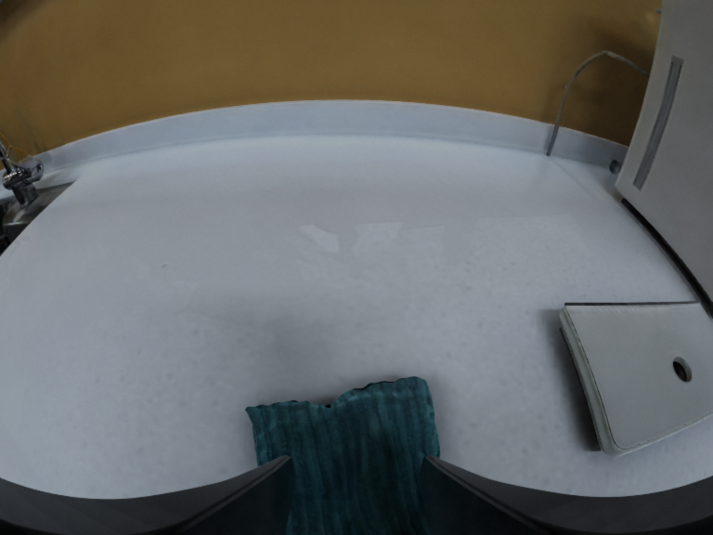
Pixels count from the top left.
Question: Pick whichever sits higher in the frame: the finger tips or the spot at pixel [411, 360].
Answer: In the frame, the spot at pixel [411, 360] appears higher than the finger tips.

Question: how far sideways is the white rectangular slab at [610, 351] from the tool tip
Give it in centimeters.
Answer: Roughly 14.9 centimeters to the right for the white rectangular slab at [610, 351].

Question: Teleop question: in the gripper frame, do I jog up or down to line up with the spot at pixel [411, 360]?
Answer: In the end effector's frame, the vertical direction toward the spot at pixel [411, 360] is down.

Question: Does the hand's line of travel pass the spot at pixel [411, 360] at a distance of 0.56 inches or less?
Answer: no

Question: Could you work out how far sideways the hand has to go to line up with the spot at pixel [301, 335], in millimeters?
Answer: 33 millimeters to the left, more or less.

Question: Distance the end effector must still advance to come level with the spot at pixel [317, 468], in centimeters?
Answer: Approximately 1.3 centimeters.

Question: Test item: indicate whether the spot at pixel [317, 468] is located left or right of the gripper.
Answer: It's left for the spot at pixel [317, 468].

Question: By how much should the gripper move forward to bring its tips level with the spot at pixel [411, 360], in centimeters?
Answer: 8.2 centimeters ahead.

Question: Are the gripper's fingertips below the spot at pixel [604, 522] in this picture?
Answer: No.

